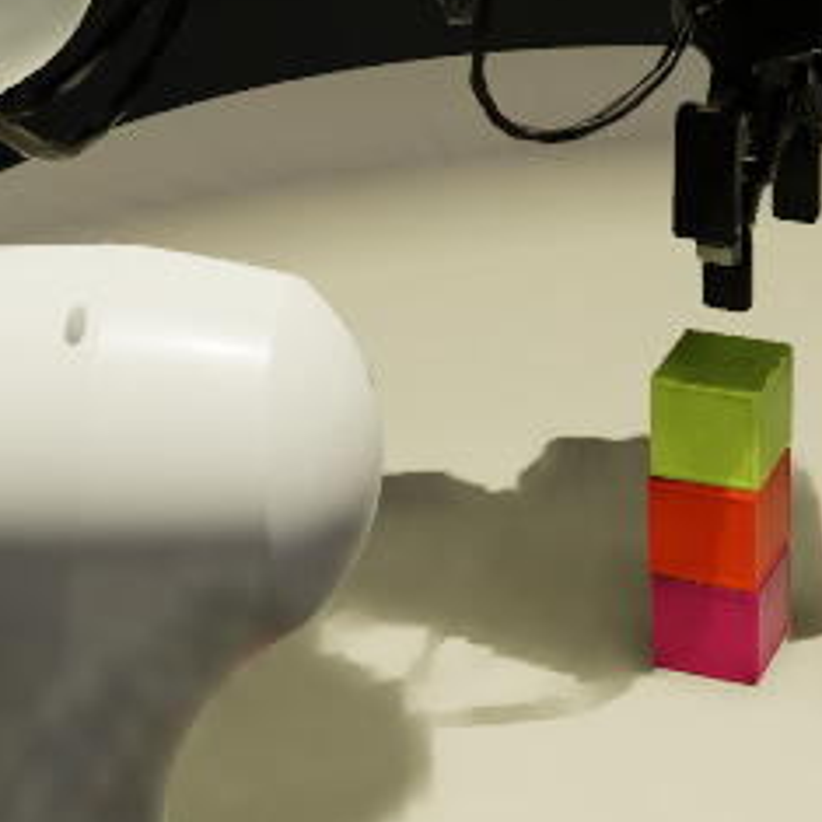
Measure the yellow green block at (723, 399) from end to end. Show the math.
True span ≈ 7.1 cm
Endpoints: (710, 485), (733, 335)
Span in pixels = √((733 - 710)² + (485 - 335)²) = 152 px
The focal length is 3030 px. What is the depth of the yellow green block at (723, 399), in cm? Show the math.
Distance from the camera = focal length × true span / span in pixels = 3030 × 7.1 / 152 = 141.5 cm
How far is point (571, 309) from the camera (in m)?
1.801
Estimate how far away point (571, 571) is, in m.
1.544
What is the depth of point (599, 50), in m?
2.151
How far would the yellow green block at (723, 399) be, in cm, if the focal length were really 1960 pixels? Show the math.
Distance from the camera = focal length × true span / span in pixels = 1960 × 7.1 / 152 = 91.6 cm
